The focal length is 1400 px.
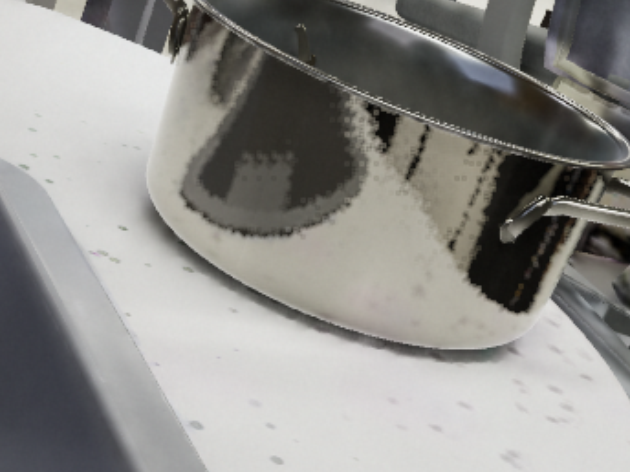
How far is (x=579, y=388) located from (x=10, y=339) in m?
0.152

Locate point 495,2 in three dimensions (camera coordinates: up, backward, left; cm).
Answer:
(27.3, -163.1, -21.1)

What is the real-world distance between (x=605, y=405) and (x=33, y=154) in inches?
6.70

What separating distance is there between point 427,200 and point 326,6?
0.120 metres

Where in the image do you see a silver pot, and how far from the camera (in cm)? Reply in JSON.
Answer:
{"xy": [348, 205], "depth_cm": 33.2}

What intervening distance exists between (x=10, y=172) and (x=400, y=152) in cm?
10.5

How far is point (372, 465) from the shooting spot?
28.9 centimetres

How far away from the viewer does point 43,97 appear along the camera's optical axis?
444mm

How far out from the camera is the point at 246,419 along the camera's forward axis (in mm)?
288

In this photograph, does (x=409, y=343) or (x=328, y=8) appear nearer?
(x=409, y=343)

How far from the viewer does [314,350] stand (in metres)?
0.334

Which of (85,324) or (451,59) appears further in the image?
(451,59)

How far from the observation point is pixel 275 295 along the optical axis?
346mm

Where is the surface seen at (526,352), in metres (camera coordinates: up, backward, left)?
(-0.032, -0.387, -0.059)

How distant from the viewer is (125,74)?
0.506 m

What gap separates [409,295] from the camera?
0.341 meters

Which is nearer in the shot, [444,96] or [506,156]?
[506,156]

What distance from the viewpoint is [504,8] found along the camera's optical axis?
1.617 meters
